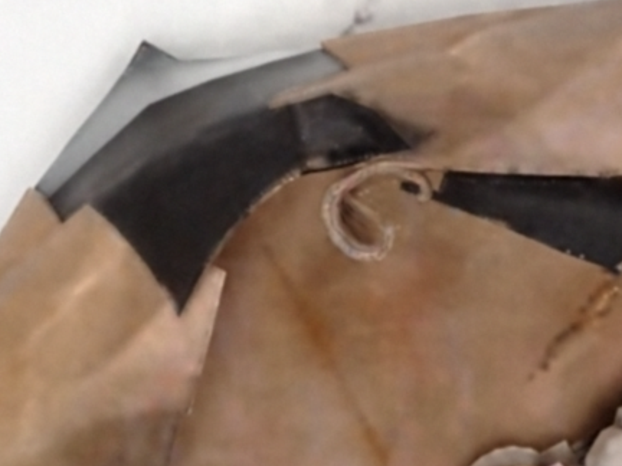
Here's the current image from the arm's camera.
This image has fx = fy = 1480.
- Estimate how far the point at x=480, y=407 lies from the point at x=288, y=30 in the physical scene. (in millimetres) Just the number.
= 82
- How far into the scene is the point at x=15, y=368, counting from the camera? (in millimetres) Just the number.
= 215
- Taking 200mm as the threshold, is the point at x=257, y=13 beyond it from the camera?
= yes
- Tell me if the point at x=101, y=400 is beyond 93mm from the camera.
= yes
